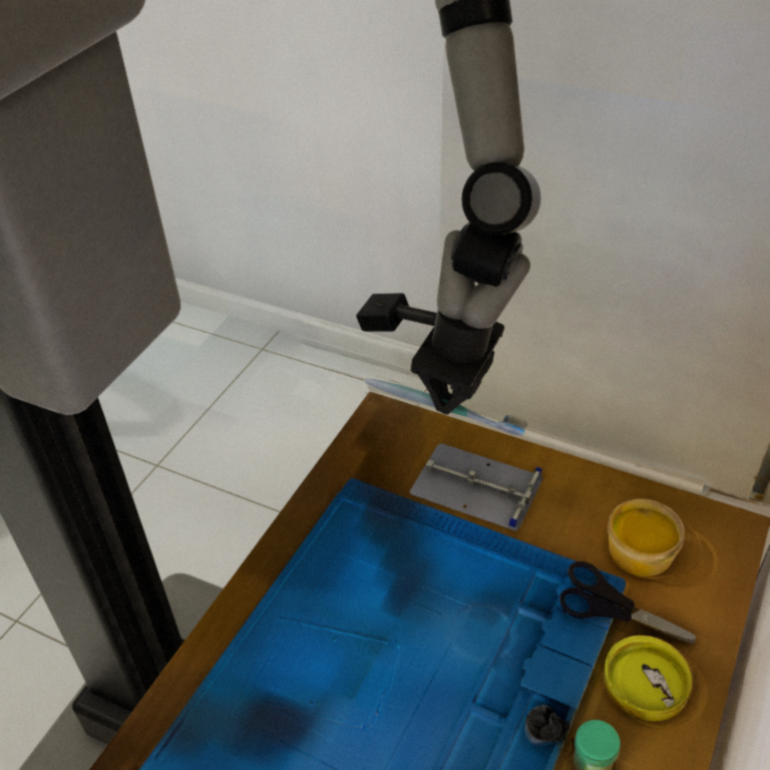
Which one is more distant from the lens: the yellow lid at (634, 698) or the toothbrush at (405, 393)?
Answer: toothbrush
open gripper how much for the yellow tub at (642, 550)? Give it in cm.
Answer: 6.9
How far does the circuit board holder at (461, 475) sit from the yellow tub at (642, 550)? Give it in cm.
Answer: 20.2
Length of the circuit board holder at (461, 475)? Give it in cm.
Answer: 11.9
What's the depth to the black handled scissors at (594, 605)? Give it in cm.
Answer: 81.5
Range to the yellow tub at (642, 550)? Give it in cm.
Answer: 85.4
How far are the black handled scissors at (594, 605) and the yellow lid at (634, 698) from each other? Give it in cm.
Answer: 8.5
